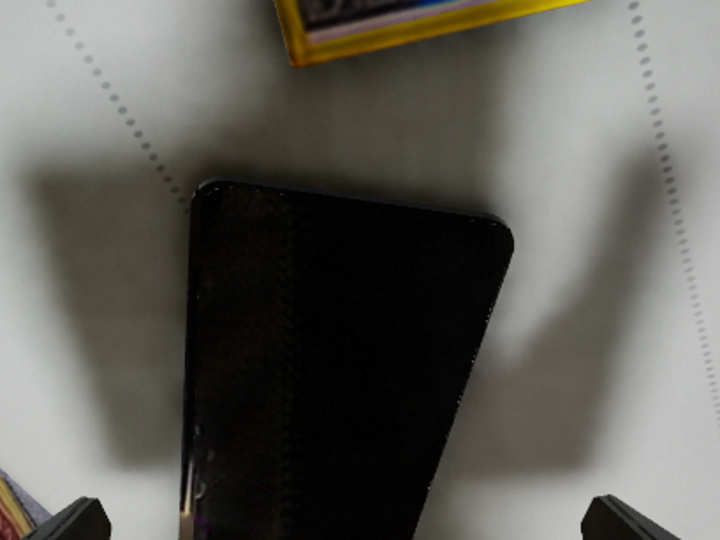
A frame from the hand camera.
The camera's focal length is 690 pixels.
Operator: How much distance separates the camera from the black phone screen at (308, 331)?
[A] 0.332 m
[B] 0.165 m
Robot: [B] 0.165 m
Operator: Depth check: which is nearer the camera, point (664, 306) or point (198, 124)?
[A] point (664, 306)
[B] point (198, 124)
Robot: [B] point (198, 124)
Operator: Depth of point (235, 95) from the viewer?
[A] 0.278 m
[B] 0.137 m
Robot: [B] 0.137 m
Operator: What is the distance between the black phone screen at (308, 331) and point (235, 95), measured point to point?
[A] 0.121 m
[B] 0.058 m
Robot: [B] 0.058 m
Operator: What distance is point (451, 83) from the camera at?
[A] 0.048 m
[B] 0.136 m
[C] 0.081 m
[D] 0.028 m
Robot: [B] 0.136 m
